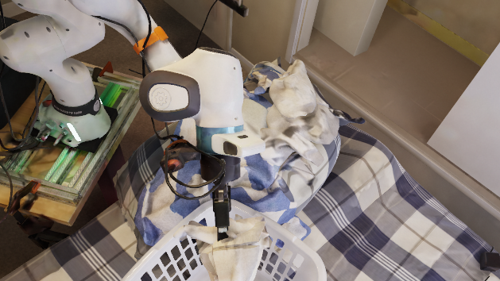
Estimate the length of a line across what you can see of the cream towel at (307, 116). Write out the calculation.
Actual span: about 21.1 cm
Edges: (270, 108), (339, 124)
Apparent span = sqrt((339 - 270)^2 + (124 - 108)^2) = 71 px
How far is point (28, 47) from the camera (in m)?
0.937
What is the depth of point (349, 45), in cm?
228.1
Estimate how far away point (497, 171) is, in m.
1.839
